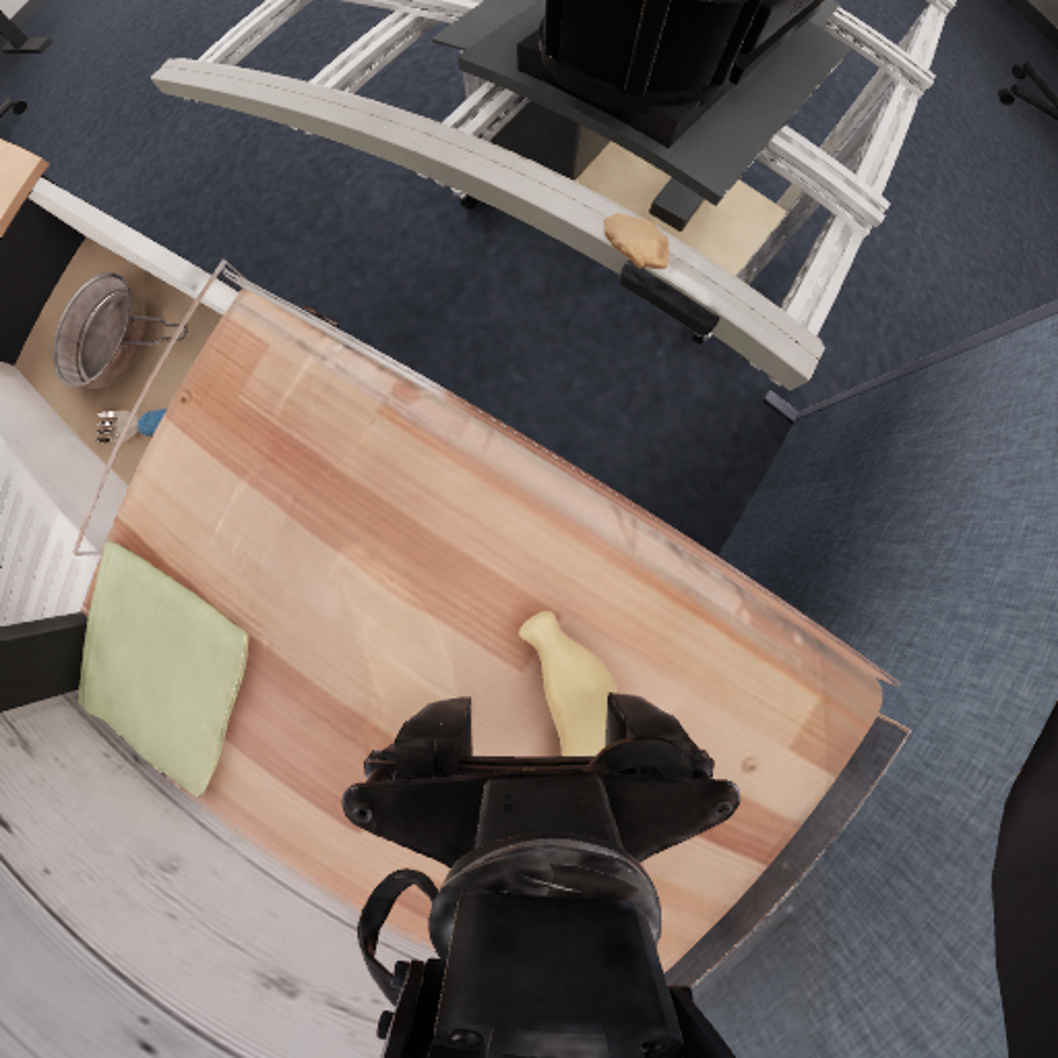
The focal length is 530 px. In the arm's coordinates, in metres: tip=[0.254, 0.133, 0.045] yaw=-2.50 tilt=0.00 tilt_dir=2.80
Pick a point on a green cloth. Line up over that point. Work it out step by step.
Green cloth: at (158, 689)
Spot straight below the gripper: (536, 690)
Offset right in the picture: about -0.195 m
Offset up in the picture: about -0.013 m
Picture right, in the arm's axes = (cos(yaw), sin(yaw)) = (cos(-2.50), sin(-2.50)) = (-0.801, -0.598)
Picture up, in the arm's axes = (-sin(yaw), cos(yaw)) = (0.598, -0.801)
Move = offset right * picture right + offset up * picture up = -0.195 * (-0.801, -0.598) + (-0.013) * (0.598, -0.801) = (0.148, 0.127) m
Goal = tip + move = (0.254, 0.133) + (0.148, 0.127) = (0.402, 0.260) m
Length of the move = sqrt(0.148^2 + 0.127^2) = 0.195 m
Already lined up (within 0.02 m)? 0.195 >= 0.02, so no
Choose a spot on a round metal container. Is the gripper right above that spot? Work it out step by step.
Round metal container: at (116, 325)
Spot straight below the gripper: (536, 690)
Offset right in the picture: about -0.348 m
Offset up in the picture: about 0.241 m
Picture right, in the arm's axes = (cos(yaw), sin(yaw)) = (cos(-2.50), sin(-2.50)) = (-0.801, -0.598)
Picture up, in the arm's axes = (-sin(yaw), cos(yaw)) = (0.598, -0.801)
Move = offset right * picture right + offset up * picture up = -0.348 * (-0.801, -0.598) + 0.241 * (0.598, -0.801) = (0.423, 0.015) m
Goal = tip + move = (0.254, 0.133) + (0.423, 0.015) = (0.677, 0.148) m
Length of the move = sqrt(0.423^2 + 0.015^2) = 0.423 m
Lined up (within 0.02 m)? 0.423 >= 0.02, so no
